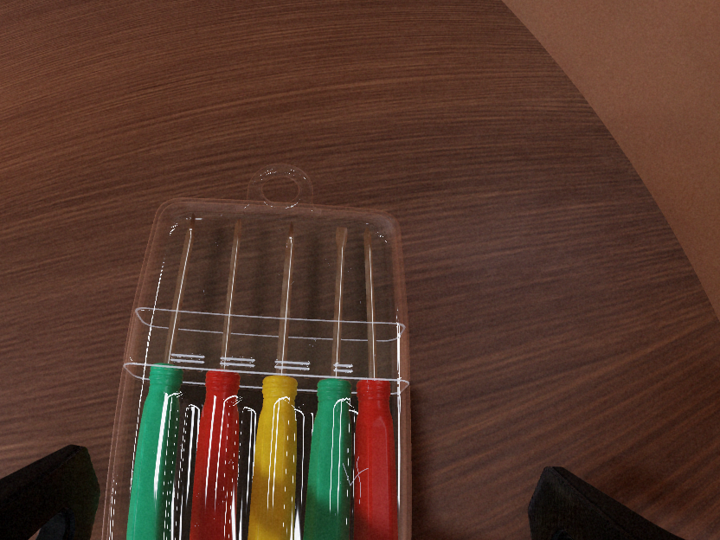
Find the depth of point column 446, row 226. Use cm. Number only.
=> 17.0
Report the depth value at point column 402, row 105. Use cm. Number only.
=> 19.6
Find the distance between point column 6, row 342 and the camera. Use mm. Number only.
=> 126
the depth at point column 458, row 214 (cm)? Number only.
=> 17.4
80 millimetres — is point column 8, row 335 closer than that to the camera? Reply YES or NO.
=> NO.
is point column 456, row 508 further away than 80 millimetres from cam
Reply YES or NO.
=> YES.
